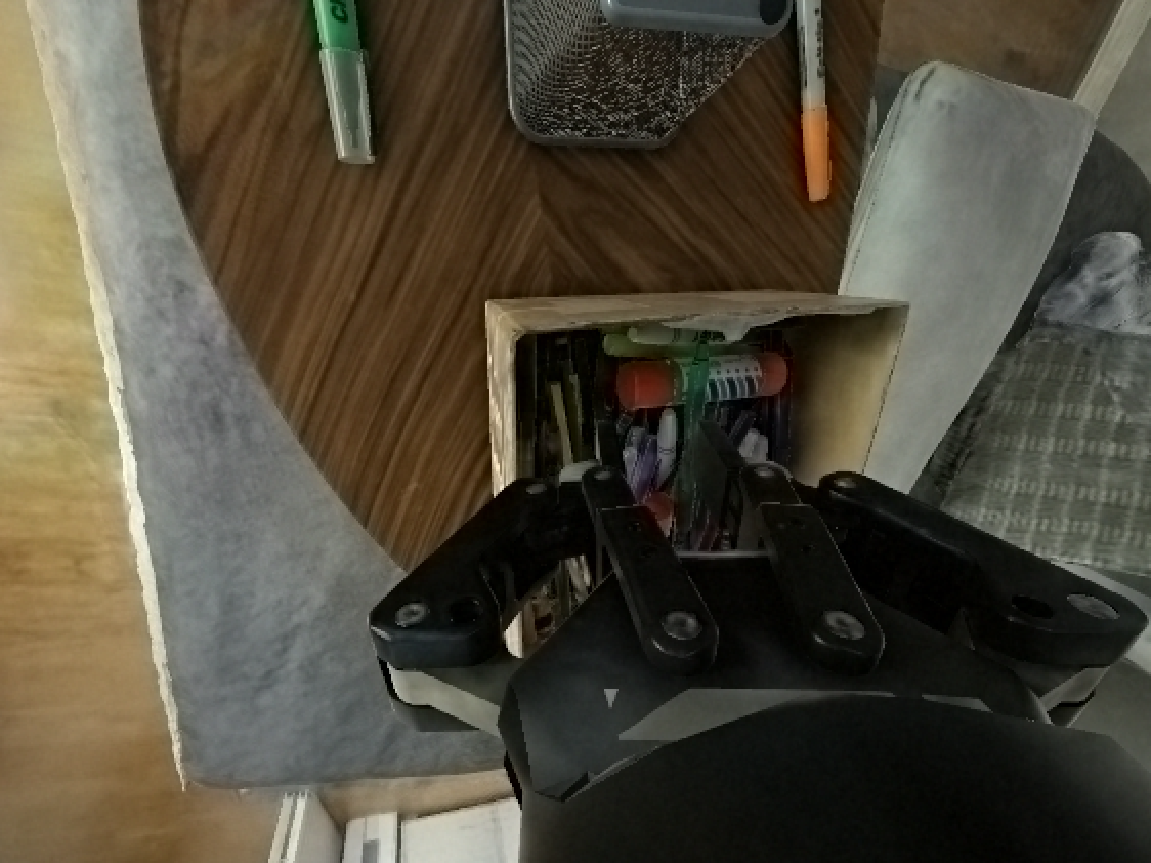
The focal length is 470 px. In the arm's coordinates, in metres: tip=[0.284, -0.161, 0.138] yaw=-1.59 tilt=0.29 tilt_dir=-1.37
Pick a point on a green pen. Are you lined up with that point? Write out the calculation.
Green pen: pixel (695, 386)
Spot straight below the gripper: (571, 380)
Gap right in the picture ~ 0.056 m
Gap up in the picture ~ 0.001 m
Picture right, in the arm's axes = (cos(yaw), sin(yaw)) = (cos(-1.59), sin(-1.59)) = (-0.019, -1.000)
Picture up, in the arm's axes = (-sin(yaw), cos(yaw)) = (1.000, -0.019)
Move = gap right * picture right + gap up * picture up = 0.056 * (-0.019, -1.000) + 0.001 * (1.000, -0.019) = (0.000, -0.056) m
New position = tip + move = (0.284, -0.161) + (0.000, -0.056) = (0.284, -0.217) m
Distance to move = sqrt(0.000**2 + (-0.056)**2) = 0.056 m
Lined up (within 0.02 m)? 0.056 >= 0.02, so no
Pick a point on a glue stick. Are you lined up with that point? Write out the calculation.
Glue stick: pixel (750, 378)
Spot straight below the gripper: (571, 380)
Gap right in the picture ~ 0.101 m
Gap up in the picture ~ -0.003 m
Picture right, in the arm's axes = (cos(yaw), sin(yaw)) = (cos(-1.59), sin(-1.59)) = (-0.019, -1.000)
Picture up, in the arm's axes = (-sin(yaw), cos(yaw)) = (1.000, -0.019)
Move = gap right * picture right + gap up * picture up = 0.101 * (-0.019, -1.000) + (-0.003) * (1.000, -0.019) = (-0.005, -0.101) m
New position = tip + move = (0.284, -0.161) + (-0.005, -0.101) = (0.279, -0.262) m
Distance to move = sqrt((-0.005)**2 + (-0.101)**2) = 0.101 m
Lined up (within 0.02 m)? 0.101 >= 0.02, so no
